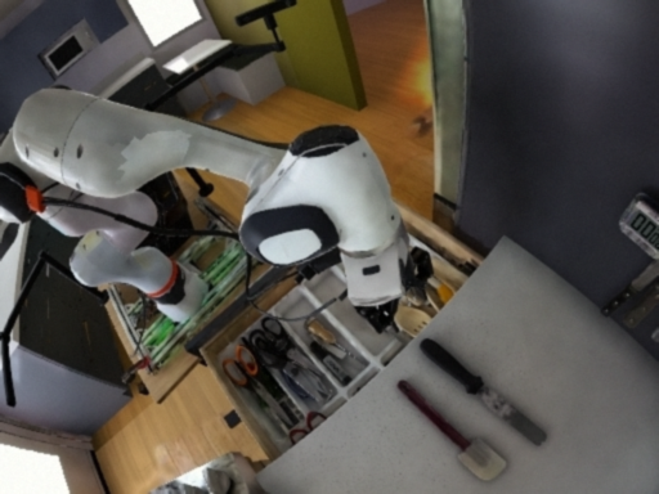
- Based on this photo, what's the distance between point [252, 144] and the dark red handled spatula @ [470, 456]?
- about 55.9 centimetres
- Find the real distance, not the image one, between the black handled scissors @ [297, 356] and the drawer @ [232, 319].
- about 18.5 centimetres
- Less than 90 centimetres from the camera: is that where the dark red handled spatula @ [470, 456] is?
- yep
